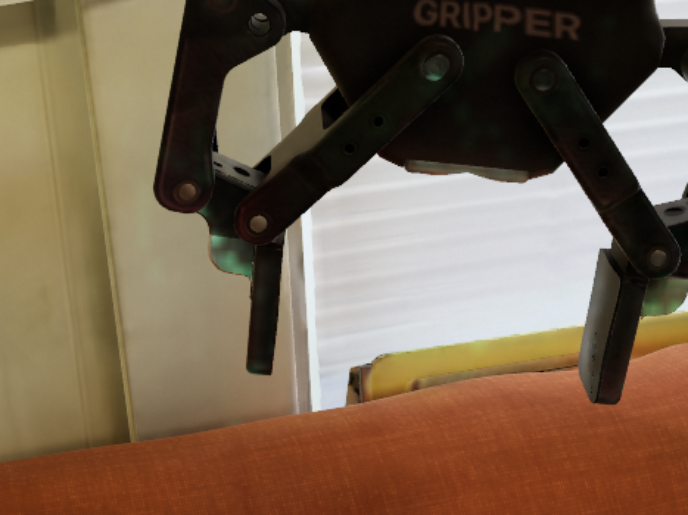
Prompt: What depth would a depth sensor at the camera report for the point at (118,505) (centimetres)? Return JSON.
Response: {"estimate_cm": 67.9}

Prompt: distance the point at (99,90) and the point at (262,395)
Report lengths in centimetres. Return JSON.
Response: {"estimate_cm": 23.6}

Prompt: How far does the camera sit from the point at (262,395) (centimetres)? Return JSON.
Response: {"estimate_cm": 78.9}

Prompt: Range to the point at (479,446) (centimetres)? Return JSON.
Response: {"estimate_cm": 73.1}

